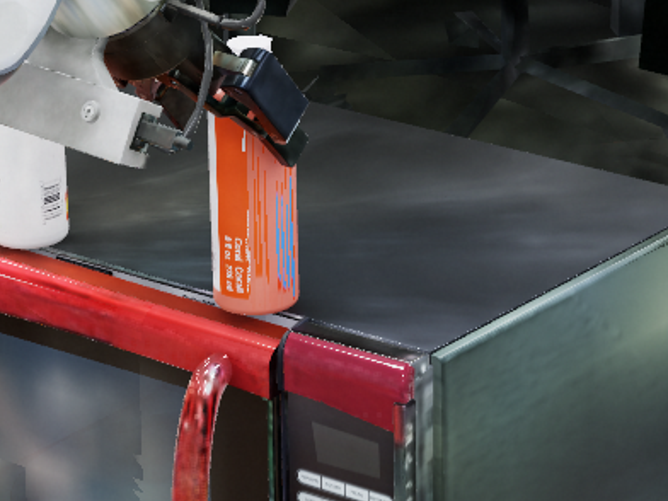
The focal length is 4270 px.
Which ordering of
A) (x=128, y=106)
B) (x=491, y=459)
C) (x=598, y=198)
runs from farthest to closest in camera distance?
1. (x=598, y=198)
2. (x=491, y=459)
3. (x=128, y=106)

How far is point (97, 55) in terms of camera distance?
2.361 metres

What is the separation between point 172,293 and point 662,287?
0.308 metres

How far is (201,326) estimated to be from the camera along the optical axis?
99.94 inches

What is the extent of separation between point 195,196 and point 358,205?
10.7cm

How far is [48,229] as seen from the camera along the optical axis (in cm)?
263.8

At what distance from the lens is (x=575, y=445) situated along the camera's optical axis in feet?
8.554

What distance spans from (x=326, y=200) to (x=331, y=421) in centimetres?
25.4

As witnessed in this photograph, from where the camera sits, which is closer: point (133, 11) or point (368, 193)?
point (133, 11)

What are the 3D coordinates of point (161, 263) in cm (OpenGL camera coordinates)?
(-10.6, -0.8, -261.6)

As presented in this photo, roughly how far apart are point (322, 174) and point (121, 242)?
170 mm

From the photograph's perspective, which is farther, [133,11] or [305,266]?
[305,266]

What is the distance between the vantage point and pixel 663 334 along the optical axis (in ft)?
8.738

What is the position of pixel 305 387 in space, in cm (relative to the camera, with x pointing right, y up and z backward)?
(-1.6, -8.0, -250.1)

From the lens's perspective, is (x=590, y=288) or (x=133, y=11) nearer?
(x=133, y=11)

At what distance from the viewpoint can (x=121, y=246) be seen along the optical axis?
2644 mm

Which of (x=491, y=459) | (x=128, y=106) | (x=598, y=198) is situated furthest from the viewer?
(x=598, y=198)

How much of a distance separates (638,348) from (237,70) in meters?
0.379

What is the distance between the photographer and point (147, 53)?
2.386 m

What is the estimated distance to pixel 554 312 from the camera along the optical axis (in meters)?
2.558

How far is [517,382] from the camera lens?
254.1cm

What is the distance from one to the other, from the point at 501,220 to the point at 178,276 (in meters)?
0.217

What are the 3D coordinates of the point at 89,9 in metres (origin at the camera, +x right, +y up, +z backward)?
(-0.134, 0.132, -2.339)
